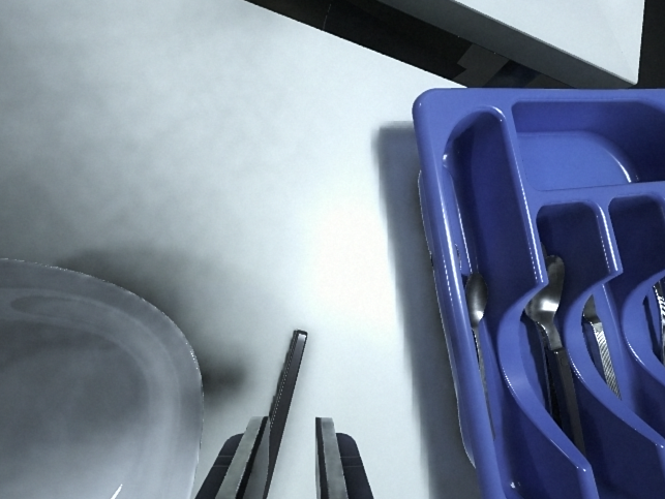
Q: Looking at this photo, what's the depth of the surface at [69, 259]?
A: 0.15 meters
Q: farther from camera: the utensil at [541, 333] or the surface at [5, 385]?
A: The utensil at [541, 333]
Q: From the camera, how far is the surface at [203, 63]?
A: 0.19 meters
